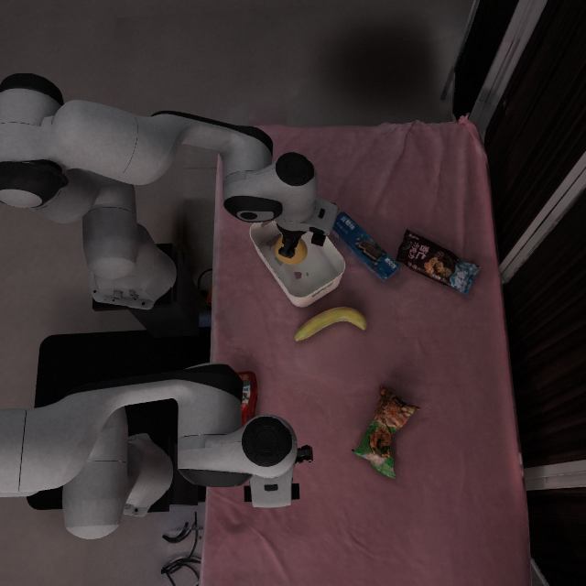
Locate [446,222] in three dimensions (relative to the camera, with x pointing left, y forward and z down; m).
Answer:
(-0.410, 1.674, -0.187)

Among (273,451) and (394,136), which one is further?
(394,136)

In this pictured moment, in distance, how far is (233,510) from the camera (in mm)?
1452

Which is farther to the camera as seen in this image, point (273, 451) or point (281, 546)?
point (281, 546)

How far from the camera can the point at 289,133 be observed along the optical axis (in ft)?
5.84

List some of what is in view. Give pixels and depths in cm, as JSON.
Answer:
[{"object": "blue cookie box", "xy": [375, 253], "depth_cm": 160.3}, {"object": "yellow banana", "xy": [344, 315], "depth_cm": 156.4}]

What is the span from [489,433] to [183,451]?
86.0 cm

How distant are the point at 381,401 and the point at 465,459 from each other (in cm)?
23.5

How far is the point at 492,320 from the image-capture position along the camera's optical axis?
1582 mm

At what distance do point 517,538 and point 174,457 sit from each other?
81.1 centimetres

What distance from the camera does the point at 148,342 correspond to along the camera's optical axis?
7.110 ft

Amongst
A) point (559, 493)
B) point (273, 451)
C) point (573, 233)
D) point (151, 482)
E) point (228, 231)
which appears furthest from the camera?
point (228, 231)

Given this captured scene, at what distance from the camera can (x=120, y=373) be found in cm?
213.5

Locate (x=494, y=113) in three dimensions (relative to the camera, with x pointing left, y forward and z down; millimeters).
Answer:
(-738, 2292, -658)

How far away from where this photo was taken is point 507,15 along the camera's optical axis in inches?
77.61

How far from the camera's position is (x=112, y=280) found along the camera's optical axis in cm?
153.6

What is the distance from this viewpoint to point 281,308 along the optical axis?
63.40 inches

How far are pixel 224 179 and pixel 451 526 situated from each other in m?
0.93
